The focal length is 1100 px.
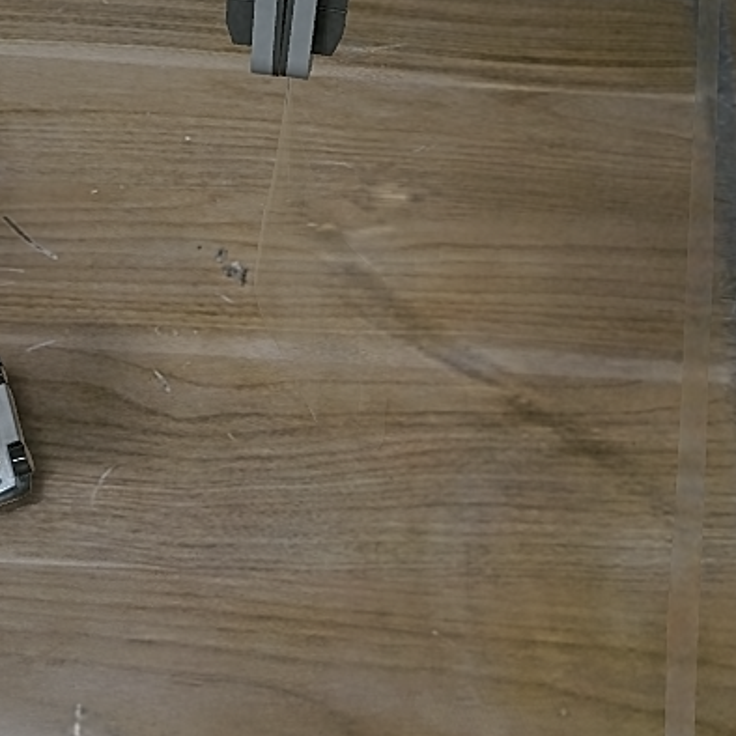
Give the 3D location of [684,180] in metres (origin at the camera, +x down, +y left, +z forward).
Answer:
(-0.104, -0.175, 0.597)

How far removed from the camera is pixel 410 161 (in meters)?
0.593

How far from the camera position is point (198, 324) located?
550 millimetres

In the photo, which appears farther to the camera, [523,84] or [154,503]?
[523,84]

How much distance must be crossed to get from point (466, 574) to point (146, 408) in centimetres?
17.1

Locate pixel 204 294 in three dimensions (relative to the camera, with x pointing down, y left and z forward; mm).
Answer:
(-38, 83, 556)

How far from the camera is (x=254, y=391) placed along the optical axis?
537 mm

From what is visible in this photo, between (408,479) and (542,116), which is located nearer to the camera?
(408,479)

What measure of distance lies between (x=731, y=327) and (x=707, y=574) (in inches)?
5.15

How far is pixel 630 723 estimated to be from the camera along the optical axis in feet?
1.593

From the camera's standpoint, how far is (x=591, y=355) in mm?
553

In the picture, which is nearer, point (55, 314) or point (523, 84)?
point (55, 314)

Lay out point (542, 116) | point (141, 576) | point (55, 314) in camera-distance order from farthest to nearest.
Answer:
point (542, 116), point (55, 314), point (141, 576)

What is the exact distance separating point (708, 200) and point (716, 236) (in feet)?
0.073

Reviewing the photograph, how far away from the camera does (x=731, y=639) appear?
502mm

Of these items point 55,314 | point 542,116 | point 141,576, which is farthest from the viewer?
point 542,116

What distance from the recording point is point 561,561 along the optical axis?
51.2 centimetres

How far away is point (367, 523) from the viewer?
514mm

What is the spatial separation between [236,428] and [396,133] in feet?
0.626

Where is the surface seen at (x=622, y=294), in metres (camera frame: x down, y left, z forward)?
(-0.039, -0.133, 0.568)

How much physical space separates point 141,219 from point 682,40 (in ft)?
1.089

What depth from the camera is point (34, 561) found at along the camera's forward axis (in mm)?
500

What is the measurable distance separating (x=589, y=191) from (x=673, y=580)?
212 mm
